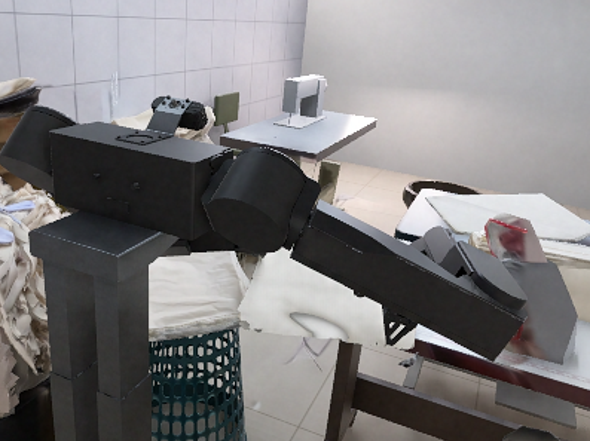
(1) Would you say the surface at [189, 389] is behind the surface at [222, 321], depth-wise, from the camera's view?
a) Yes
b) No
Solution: a
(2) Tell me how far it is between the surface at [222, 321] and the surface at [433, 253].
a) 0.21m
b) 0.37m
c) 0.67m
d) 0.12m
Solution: c
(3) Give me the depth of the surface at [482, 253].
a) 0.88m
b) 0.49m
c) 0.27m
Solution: a
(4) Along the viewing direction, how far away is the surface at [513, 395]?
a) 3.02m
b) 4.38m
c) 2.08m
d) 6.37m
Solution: c
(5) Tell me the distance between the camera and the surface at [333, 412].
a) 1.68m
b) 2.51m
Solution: a
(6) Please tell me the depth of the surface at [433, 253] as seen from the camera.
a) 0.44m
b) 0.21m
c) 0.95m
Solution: c
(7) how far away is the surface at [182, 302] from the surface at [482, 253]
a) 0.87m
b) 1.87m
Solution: a
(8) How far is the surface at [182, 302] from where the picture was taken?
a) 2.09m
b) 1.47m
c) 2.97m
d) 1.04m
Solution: b
